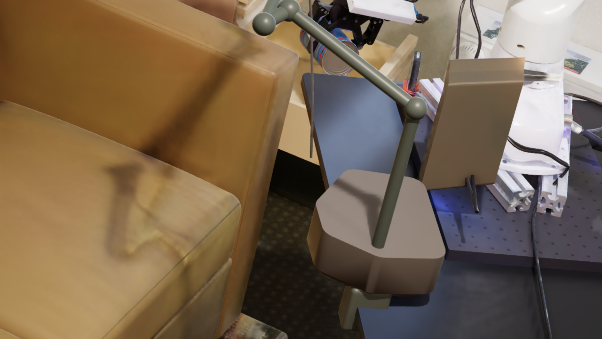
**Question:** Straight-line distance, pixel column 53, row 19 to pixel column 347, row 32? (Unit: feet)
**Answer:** 2.2

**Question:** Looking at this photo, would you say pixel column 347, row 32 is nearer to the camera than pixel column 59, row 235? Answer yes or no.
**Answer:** No

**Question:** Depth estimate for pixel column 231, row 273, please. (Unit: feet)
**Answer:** 12.0

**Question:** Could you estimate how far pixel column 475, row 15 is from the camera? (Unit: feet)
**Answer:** 10.1

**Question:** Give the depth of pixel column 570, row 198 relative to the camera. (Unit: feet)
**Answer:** 10.4

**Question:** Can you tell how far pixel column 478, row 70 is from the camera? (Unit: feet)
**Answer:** 9.6

